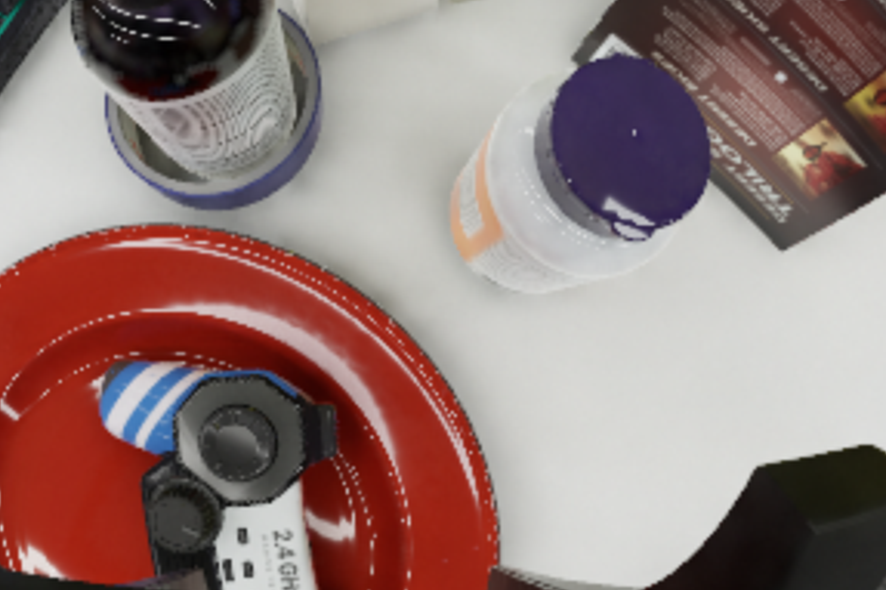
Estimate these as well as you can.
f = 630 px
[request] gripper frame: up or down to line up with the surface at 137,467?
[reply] down
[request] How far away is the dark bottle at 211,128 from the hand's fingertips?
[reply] 13.8 cm
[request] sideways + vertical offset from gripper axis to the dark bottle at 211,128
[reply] left 4.1 cm; up 10.1 cm
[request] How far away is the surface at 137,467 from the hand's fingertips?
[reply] 12.3 cm
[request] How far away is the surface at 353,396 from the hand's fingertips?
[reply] 8.9 cm
